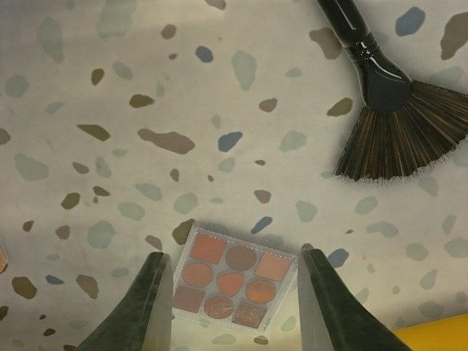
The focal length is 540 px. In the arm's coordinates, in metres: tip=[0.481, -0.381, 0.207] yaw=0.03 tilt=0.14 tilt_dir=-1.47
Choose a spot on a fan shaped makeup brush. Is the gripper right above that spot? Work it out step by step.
Fan shaped makeup brush: at (413, 130)
Spot straight below the gripper: (233, 110)
Error right in the image ≈ 0.093 m
Error up in the image ≈ -0.007 m
Image right, in the arm's axes = (cos(yaw), sin(yaw)) = (cos(0.03), sin(0.03)) = (1.000, 0.030)
Image up, in the arm's axes = (-sin(yaw), cos(yaw)) = (-0.030, 1.000)
Move = error right × image right + error up × image up = 0.093 × (1.000, 0.030) + (-0.007) × (-0.030, 1.000) = (0.093, -0.004) m
New position = tip + move = (0.481, -0.381) + (0.093, -0.004) = (0.574, -0.385) m
Distance to move = √(0.093² + (-0.004)²) = 0.093 m
Lined up (within 0.02 m)? 0.093 ≥ 0.02, so no
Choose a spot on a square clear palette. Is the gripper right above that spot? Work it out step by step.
Square clear palette: at (229, 292)
Spot straight below the gripper: (233, 110)
Error right in the image ≈ -0.002 m
Error up in the image ≈ -0.114 m
Image right, in the arm's axes = (cos(yaw), sin(yaw)) = (cos(0.03), sin(0.03)) = (1.000, 0.030)
Image up, in the arm's axes = (-sin(yaw), cos(yaw)) = (-0.030, 1.000)
Move = error right × image right + error up × image up = -0.002 × (1.000, 0.030) + (-0.114) × (-0.030, 1.000) = (0.001, -0.114) m
New position = tip + move = (0.481, -0.381) + (0.001, -0.114) = (0.482, -0.495) m
Distance to move = √(0.001² + (-0.114)²) = 0.114 m
Lined up (within 0.02 m)? 0.114 ≥ 0.02, so no
